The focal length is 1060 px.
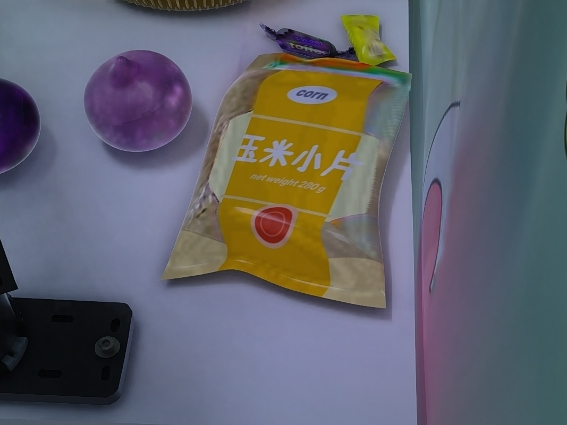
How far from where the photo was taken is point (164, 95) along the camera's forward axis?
75.1cm

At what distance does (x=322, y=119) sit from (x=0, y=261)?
256 mm

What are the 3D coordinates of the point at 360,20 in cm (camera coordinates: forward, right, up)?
(86.2, 6.3, 15.5)

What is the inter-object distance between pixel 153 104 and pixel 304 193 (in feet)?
0.42

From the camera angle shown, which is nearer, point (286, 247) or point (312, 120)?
point (286, 247)

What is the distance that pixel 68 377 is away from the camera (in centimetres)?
66.1

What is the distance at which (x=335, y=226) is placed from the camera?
0.70m

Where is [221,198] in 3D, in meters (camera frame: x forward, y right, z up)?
(0.716, -0.042, 0.009)

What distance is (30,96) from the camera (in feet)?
2.54

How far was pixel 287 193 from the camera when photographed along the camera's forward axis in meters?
0.71

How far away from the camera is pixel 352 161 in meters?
0.73

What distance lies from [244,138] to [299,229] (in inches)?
3.44

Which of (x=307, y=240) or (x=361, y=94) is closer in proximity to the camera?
(x=307, y=240)

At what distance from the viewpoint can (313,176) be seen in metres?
0.72

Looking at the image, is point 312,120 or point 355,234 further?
point 312,120

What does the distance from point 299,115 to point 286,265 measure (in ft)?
0.38

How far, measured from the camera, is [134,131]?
75.0 centimetres
